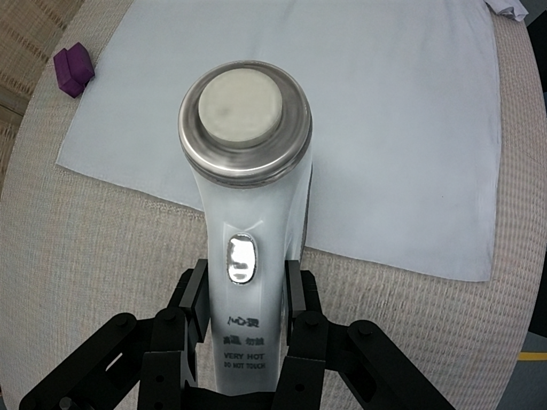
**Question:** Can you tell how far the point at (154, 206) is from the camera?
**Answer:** 238 millimetres

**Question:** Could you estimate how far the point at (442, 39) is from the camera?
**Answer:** 247 millimetres

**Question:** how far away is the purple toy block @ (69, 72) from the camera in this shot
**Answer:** 222 millimetres

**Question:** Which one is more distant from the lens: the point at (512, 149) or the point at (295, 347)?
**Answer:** The point at (512, 149)

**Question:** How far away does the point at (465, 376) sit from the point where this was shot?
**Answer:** 212 millimetres

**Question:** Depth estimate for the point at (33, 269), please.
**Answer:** 234 millimetres

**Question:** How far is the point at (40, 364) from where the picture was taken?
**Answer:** 222 millimetres

